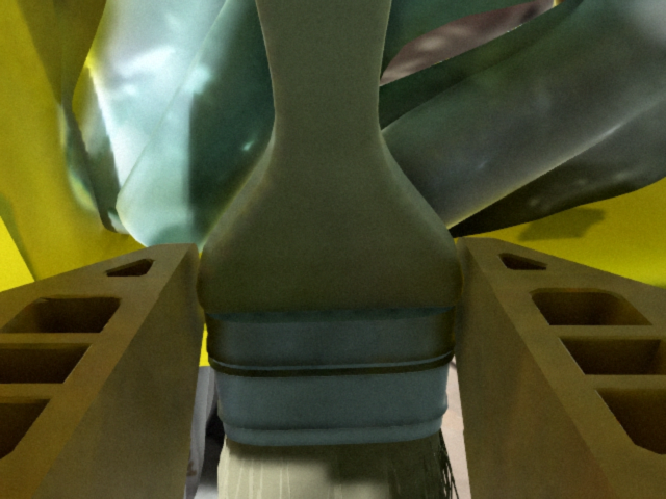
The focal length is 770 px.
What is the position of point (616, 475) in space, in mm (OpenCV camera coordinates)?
(22, 17, 60)

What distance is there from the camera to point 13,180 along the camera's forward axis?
0.452ft

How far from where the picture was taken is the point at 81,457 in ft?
0.224

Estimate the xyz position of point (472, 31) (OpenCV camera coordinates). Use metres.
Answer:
(0.029, -0.045, 0.160)

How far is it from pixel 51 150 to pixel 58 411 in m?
0.095

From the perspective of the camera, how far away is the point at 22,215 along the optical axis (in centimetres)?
14.0

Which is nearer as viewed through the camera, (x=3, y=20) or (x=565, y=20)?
(x=565, y=20)

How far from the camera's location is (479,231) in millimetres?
138

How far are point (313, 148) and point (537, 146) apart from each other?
0.040m

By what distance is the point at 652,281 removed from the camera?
0.144m

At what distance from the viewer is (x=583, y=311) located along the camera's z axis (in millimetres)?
96

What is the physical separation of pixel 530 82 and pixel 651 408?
2.15 inches

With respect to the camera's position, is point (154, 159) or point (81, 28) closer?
point (154, 159)

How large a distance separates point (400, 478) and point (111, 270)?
0.065m

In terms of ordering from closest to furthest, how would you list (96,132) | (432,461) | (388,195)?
(388,195)
(432,461)
(96,132)

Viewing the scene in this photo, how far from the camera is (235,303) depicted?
109mm

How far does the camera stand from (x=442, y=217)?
128 millimetres
